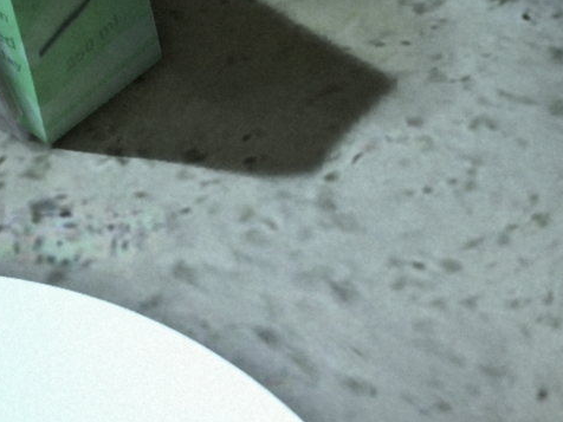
### the camera and the spot at column 241, row 180 less than 40 centimetres apart? True or false?
True

### Between the spot at column 331, row 52 and the spot at column 256, row 385, what's closest to the camera?
spot at column 256, row 385

### Estimate the camera's range to the spot at column 552, row 239. Measure in centimeters. Number only.
24.4

### What's nearer the camera in this picture, the spot at column 259, row 38 or the spot at column 59, row 255?
spot at column 59, row 255

### How far back from the lens is the spot at column 502, row 375? Measure in centimeters. Number only.
22.3

### What's the length of the vector from the spot at column 59, row 255 to the spot at column 241, row 180? Measure in centimeters. Number only.
4.8

